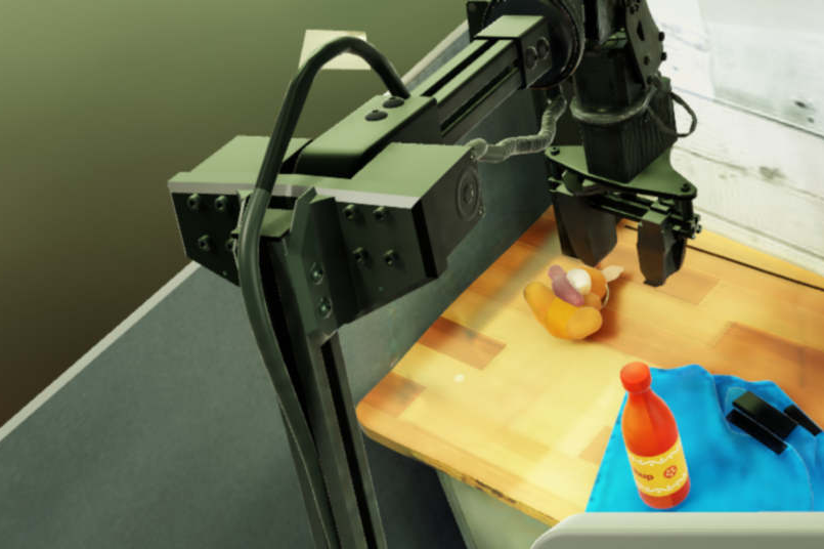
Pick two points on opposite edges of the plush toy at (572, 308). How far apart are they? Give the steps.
Physical size ≈ 4.9 cm
Edges: (571, 339), (574, 268)
Apparent size = √((574 - 571)² + (339 - 268)²) = 71 px
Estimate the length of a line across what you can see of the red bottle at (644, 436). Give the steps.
Physical size ≈ 3.1 cm
Edges: (624, 441), (677, 428)
Apparent size = √((677 - 624)² + (441 - 428)²) = 55 px
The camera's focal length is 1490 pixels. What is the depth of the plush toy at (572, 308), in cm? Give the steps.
Distance from the camera = focal length · physical size / apparent size = 1490 · 4.9 / 71 = 102.8 cm
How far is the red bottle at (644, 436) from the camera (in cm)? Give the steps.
Distance from the camera = focal length · physical size / apparent size = 1490 · 3.1 / 55 = 84.0 cm
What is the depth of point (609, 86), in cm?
76.2
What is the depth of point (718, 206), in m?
1.033
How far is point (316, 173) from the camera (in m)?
0.538
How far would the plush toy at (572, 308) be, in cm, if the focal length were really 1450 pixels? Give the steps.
Distance from the camera = focal length · physical size / apparent size = 1450 · 4.9 / 71 = 100.1 cm
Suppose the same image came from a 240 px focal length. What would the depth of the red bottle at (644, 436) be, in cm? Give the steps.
Distance from the camera = focal length · physical size / apparent size = 240 · 3.1 / 55 = 13.5 cm
